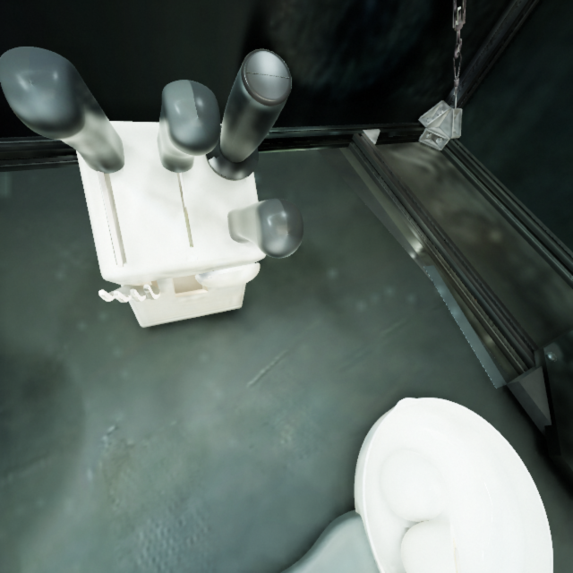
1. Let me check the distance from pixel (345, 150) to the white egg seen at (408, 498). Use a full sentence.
In the real scene, pixel (345, 150) and the white egg seen at (408, 498) are separated by 38.1 cm, point to point.
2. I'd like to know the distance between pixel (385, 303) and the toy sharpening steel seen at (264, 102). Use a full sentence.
From pixel (385, 303) to the toy sharpening steel seen at (264, 102) it is 22.7 cm.
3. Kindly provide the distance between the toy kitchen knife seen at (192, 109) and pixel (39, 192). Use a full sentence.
The distance separating the toy kitchen knife seen at (192, 109) and pixel (39, 192) is roughly 26.2 cm.
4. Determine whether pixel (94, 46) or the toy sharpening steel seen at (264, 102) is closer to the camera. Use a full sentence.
Out of pixel (94, 46) and the toy sharpening steel seen at (264, 102), closest to the camera is the toy sharpening steel seen at (264, 102).
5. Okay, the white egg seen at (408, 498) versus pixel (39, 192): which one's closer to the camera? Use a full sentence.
Of the white egg seen at (408, 498) and pixel (39, 192), nearest the camera position is the white egg seen at (408, 498).
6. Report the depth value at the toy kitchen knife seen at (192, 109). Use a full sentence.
The range from the camera to the toy kitchen knife seen at (192, 109) is 7.2 cm.
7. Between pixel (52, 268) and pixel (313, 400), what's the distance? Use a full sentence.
Pixel (52, 268) and pixel (313, 400) are 22.0 cm apart.
